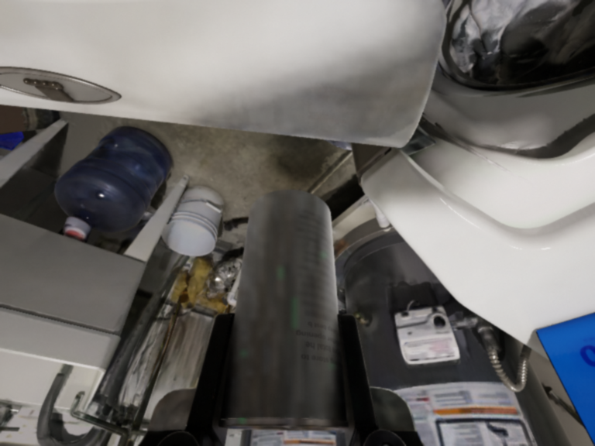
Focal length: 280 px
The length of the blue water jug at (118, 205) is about 495 millimeters.
